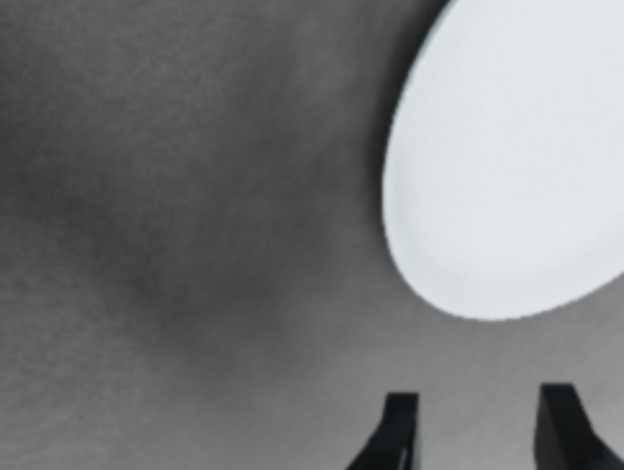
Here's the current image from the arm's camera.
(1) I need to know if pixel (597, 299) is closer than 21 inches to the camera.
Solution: yes
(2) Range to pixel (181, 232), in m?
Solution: approx. 0.200 meters
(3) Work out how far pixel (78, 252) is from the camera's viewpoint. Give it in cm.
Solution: approx. 19.6 centimeters
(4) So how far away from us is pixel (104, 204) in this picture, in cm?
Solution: approx. 18.7 centimeters
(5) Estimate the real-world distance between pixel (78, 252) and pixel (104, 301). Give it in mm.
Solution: approx. 24 millimeters
